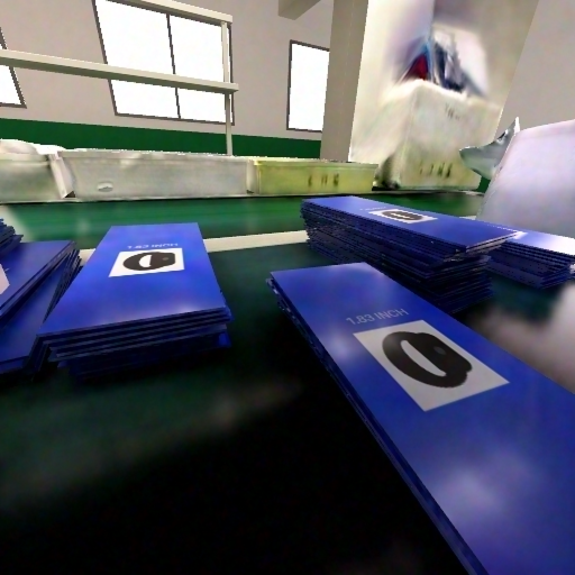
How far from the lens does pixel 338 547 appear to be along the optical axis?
65 millimetres

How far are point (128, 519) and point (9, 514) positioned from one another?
30 millimetres

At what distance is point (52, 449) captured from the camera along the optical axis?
83 mm

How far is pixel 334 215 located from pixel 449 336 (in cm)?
13.2

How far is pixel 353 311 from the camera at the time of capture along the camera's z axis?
0.11 meters

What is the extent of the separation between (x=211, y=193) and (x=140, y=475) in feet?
1.64

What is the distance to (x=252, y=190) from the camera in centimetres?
57.5

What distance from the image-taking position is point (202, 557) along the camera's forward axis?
0.06 meters

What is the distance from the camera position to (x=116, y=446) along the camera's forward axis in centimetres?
8.4

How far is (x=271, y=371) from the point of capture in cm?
11.6

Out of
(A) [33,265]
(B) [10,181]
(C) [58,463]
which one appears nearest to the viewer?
(C) [58,463]

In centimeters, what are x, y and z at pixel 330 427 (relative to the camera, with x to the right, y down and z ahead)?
(1.5, 4.8, 9.4)

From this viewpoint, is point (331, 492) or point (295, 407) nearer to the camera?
point (331, 492)

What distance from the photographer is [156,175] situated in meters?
0.46

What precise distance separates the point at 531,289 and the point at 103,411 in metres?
0.27

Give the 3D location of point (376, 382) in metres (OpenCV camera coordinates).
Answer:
(0.026, 0.027, 0.078)

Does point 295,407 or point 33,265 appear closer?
point 295,407
